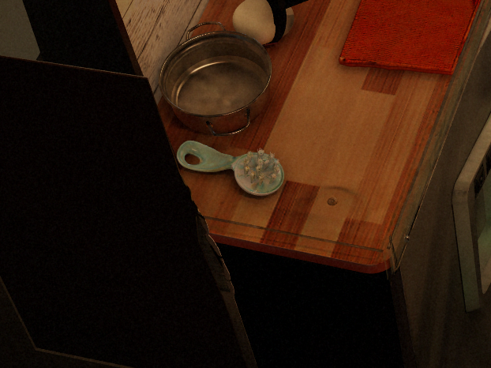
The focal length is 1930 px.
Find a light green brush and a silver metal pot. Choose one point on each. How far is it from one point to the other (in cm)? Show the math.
Light green brush: at (259, 177), depth ≈ 152.7 cm
Silver metal pot: at (216, 78), depth ≈ 163.6 cm
Gap across the image ≈ 8.5 cm
Depth gap = 163.6 - 152.7 = 10.9 cm
Distance = sqrt(gap across the image^2 + depth gap^2) = sqrt(8.5^2 + 10.9^2) = 13.8 cm
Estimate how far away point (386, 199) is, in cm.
152.3
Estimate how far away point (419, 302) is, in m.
1.647
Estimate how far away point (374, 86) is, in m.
1.606
